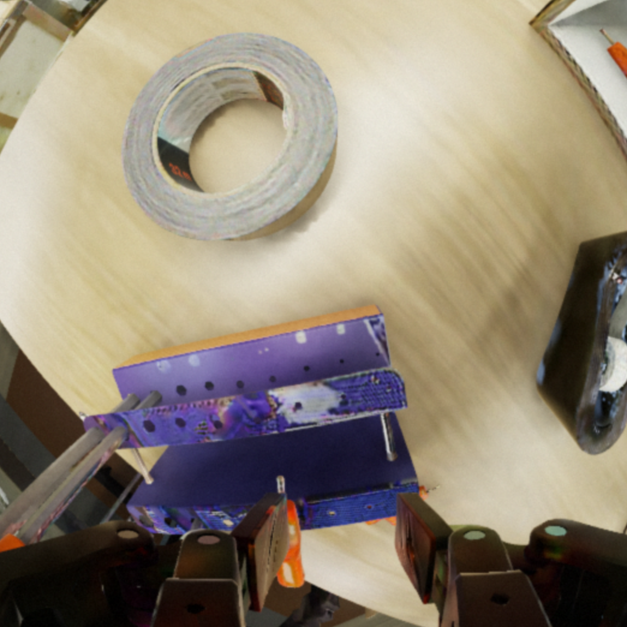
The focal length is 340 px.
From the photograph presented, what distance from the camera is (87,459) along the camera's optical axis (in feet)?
0.436

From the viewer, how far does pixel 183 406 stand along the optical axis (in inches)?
6.26

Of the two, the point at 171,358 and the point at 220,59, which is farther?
the point at 171,358

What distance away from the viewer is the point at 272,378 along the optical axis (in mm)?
233

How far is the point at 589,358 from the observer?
166mm

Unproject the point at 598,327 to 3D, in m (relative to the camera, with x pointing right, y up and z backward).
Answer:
(0.185, -0.006, -0.165)

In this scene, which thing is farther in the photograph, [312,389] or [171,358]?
[171,358]

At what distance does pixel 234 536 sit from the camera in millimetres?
65

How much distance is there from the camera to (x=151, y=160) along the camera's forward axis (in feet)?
0.544

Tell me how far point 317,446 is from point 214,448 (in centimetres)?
8.4

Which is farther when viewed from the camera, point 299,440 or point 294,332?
point 299,440

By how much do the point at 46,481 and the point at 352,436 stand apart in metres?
0.190

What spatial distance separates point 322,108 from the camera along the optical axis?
15.6 centimetres

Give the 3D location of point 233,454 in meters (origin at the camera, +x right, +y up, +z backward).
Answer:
(-0.059, -0.101, -0.226)

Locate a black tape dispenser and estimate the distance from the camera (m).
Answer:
(610, 270), 0.160 m

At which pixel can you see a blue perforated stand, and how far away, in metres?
(321, 366), 0.200 metres

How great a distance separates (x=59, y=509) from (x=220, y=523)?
0.101 m

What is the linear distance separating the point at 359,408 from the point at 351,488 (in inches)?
2.04

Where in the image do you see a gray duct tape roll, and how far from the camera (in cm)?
(302, 174), 16.4 cm

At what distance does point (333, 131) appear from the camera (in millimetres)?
158
